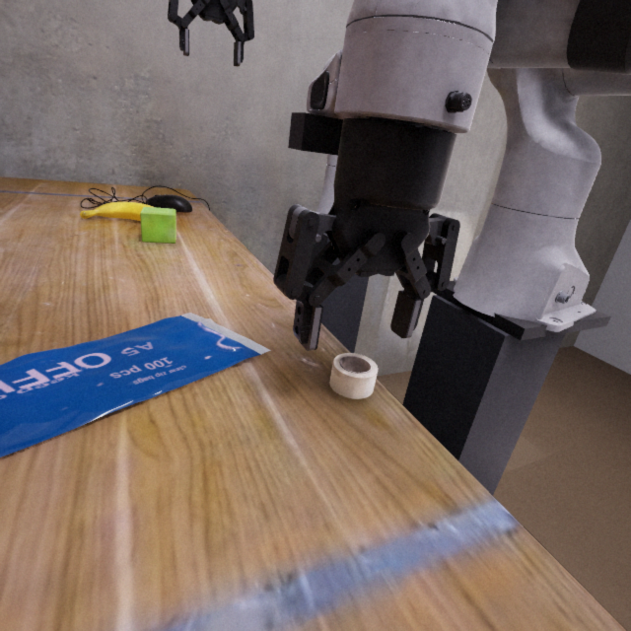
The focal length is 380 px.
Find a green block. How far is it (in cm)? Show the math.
Location: (159, 231)
Opposite edges: (141, 225), (176, 225)
Apparent size = 176 - 141 = 35 px
True size: about 5.7 cm
Depth = focal length * true size / apparent size = 380 * 5.7 / 35 = 61.9 cm
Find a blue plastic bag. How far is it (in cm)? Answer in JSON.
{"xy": [180, 355], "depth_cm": 34.5}
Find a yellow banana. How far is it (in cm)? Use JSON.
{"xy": [113, 211], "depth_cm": 77.2}
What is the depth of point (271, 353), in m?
0.381
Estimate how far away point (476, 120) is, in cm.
159.9
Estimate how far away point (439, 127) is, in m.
0.230
